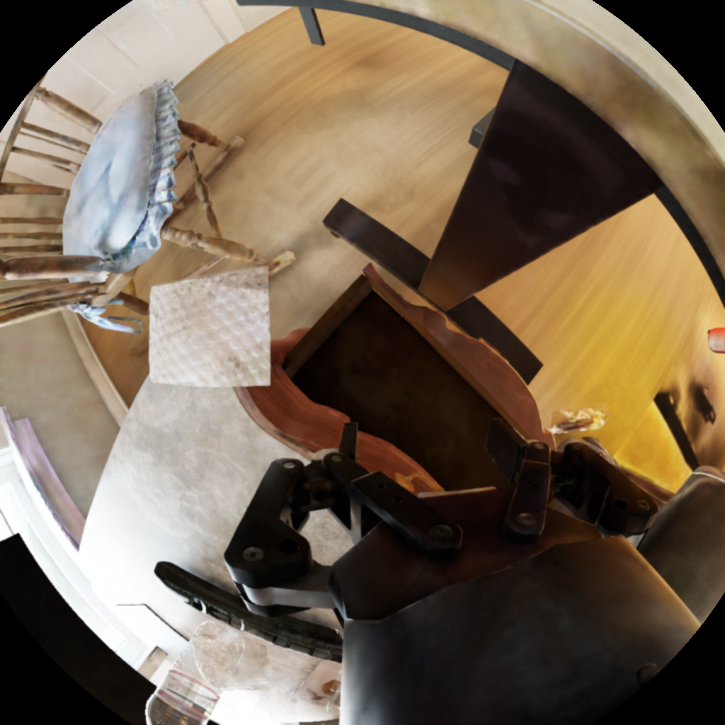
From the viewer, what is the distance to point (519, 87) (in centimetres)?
6.8

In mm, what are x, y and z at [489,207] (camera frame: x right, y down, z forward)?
(87, -106, 170)

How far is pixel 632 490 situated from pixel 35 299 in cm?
65.3

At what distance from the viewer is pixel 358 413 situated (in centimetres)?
44.0

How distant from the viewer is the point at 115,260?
0.336 meters

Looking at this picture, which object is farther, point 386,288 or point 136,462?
point 386,288

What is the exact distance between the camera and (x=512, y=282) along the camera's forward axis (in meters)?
0.686

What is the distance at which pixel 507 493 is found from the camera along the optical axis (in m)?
0.087

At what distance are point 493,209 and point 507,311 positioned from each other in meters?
0.599

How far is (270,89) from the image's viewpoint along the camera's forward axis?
27.55 inches

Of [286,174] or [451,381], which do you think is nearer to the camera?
[451,381]

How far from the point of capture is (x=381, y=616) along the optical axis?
0.151ft

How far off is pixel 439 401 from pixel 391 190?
0.585 m

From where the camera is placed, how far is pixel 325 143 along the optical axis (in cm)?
70.3

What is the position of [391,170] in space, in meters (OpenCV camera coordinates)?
(0.081, -0.529, 0.693)

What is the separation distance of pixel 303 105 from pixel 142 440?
1034 millimetres

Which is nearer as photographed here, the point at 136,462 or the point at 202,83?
the point at 136,462
